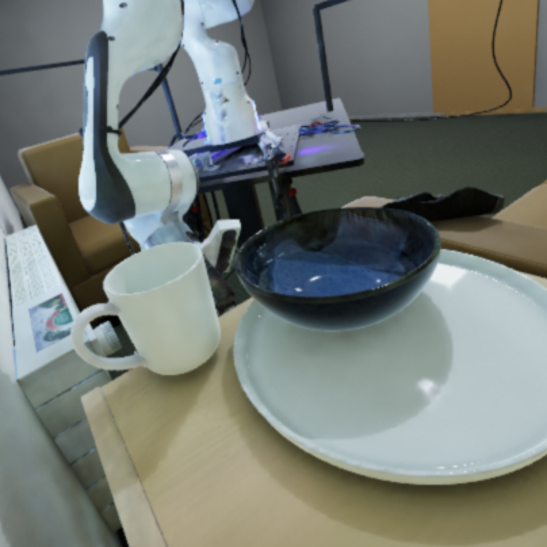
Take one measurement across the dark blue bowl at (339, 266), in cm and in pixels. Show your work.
Actual size ~ 16.9 cm
Edge pixels: (235, 269), (434, 269)
Size in the image = 434 - 235 = 199 px
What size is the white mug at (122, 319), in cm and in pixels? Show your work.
Actual size ~ 12.2 cm
Edge pixels: (70, 332), (213, 299)
Size in the image = sqrt((213 - 70)**2 + (332 - 299)**2) = 147 px
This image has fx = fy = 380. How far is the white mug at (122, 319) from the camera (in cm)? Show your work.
Depth = focal length * actual size / size in the image = 380 * 12.2 / 147 = 31.5 cm
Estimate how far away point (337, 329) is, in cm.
30.6
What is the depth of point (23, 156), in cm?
188.6
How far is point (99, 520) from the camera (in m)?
0.717
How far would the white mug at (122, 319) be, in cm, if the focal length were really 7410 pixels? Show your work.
Depth = focal length * actual size / size in the image = 7410 * 12.2 / 147 = 615.0 cm
